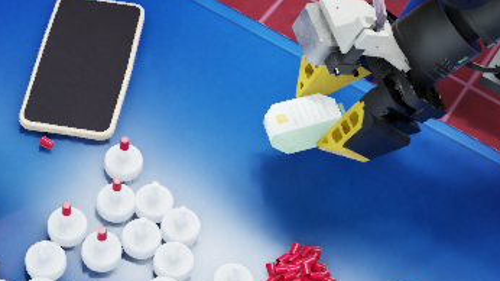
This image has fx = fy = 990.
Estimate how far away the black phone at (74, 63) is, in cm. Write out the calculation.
Actual size: about 8.6 cm
Opposite edges: (39, 53), (128, 80)
Apparent size = sqrt((128 - 39)^2 + (80 - 53)^2) = 93 px
Depth = focal length * actual size / apparent size = 990 * 8.6 / 93 = 91.5 cm
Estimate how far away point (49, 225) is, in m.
0.801
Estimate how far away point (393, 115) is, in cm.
76.4
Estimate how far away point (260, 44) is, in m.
0.926
